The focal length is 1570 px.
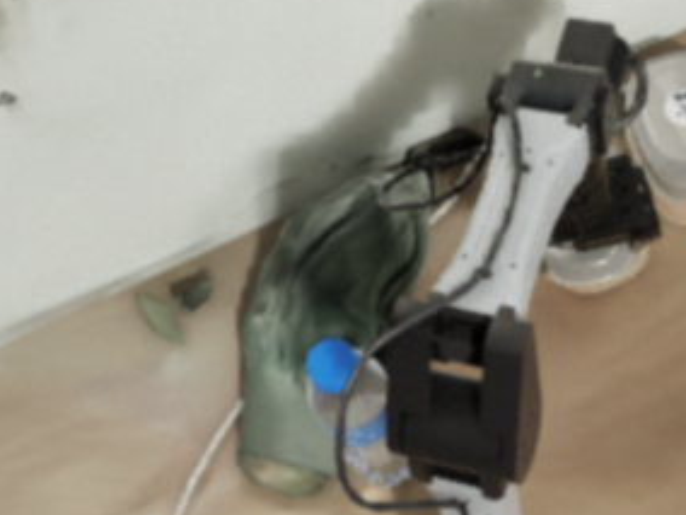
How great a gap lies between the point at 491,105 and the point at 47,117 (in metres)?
0.450

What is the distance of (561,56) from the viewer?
120.9cm

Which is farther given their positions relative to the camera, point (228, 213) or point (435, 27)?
point (228, 213)

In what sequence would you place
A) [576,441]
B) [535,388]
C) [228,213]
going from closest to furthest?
[535,388] → [576,441] → [228,213]

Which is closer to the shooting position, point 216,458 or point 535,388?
point 535,388

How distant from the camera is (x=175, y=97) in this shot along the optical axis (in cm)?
143.9

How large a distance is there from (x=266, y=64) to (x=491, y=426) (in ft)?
1.756

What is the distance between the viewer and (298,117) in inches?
59.49

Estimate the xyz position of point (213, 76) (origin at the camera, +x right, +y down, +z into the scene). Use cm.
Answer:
(-11.9, -16.7, 143.5)

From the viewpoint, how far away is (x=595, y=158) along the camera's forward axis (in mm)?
1196

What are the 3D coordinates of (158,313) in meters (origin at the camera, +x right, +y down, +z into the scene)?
(-0.187, 0.056, 1.581)

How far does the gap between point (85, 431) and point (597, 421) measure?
19.62 inches

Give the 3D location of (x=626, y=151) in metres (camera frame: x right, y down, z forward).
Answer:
(0.279, -0.105, 1.556)

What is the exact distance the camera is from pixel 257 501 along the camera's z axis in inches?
58.38

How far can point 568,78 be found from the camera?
1130 mm

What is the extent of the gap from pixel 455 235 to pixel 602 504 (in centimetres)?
30.4

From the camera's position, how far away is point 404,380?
1.036 meters

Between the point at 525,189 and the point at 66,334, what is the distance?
2.239 feet

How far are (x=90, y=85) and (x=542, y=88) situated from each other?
0.454m

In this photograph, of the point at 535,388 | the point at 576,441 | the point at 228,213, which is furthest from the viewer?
the point at 228,213

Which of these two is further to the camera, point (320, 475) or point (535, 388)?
point (320, 475)

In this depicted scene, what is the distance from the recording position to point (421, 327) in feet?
3.333

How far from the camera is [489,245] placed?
41.33 inches
